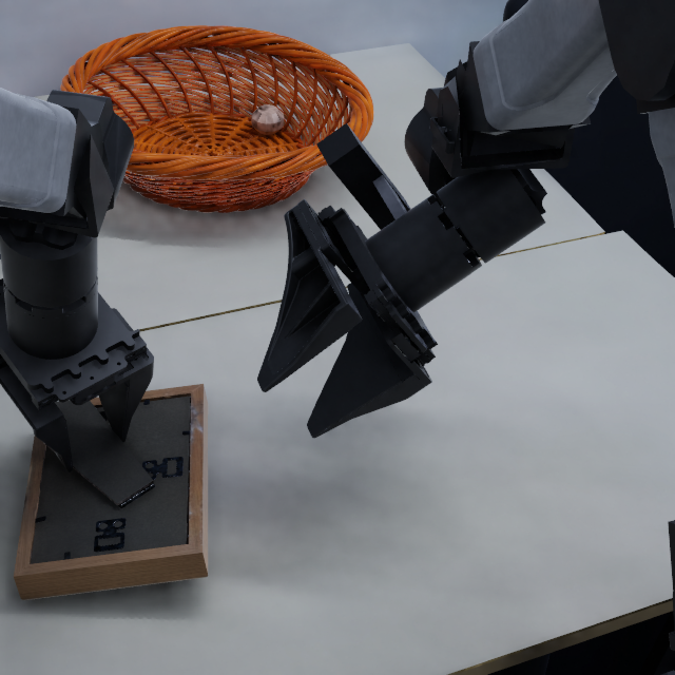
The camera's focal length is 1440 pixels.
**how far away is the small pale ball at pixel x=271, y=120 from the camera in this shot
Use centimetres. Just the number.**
139.7

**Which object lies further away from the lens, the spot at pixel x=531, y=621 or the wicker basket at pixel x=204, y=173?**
wicker basket at pixel x=204, y=173

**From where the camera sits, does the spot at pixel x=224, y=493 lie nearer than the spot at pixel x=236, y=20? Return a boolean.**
True

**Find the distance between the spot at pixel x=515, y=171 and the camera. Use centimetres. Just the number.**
91.0

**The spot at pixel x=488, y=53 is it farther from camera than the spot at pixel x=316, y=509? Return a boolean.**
False

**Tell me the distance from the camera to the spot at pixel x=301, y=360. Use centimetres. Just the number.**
89.1

